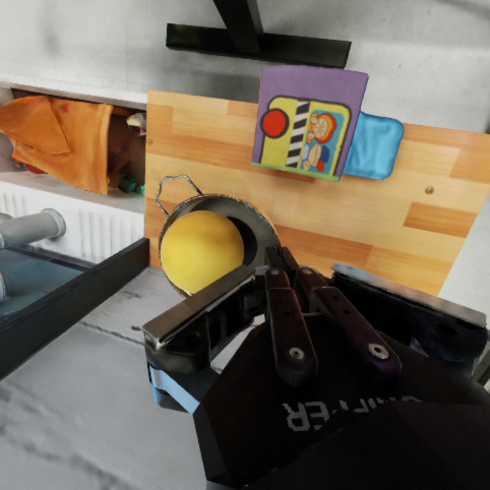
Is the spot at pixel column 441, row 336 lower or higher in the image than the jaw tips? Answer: In the image, the spot at pixel column 441, row 336 appears lower than the jaw tips.
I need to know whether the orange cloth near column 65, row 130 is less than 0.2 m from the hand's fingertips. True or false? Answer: False
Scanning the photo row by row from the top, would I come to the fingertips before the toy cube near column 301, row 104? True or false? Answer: False.
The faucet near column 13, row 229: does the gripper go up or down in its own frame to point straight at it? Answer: In the end effector's frame, the vertical direction toward the faucet near column 13, row 229 is down.
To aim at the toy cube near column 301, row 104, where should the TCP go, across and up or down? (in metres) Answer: About 0.021 m to the right and 0.114 m up.
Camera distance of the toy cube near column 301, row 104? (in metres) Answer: The camera is 0.167 m from the toy cube near column 301, row 104.
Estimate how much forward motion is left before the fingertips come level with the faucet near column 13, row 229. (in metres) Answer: About 0.141 m, forward only.
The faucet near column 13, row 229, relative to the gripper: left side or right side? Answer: Left for the faucet near column 13, row 229.
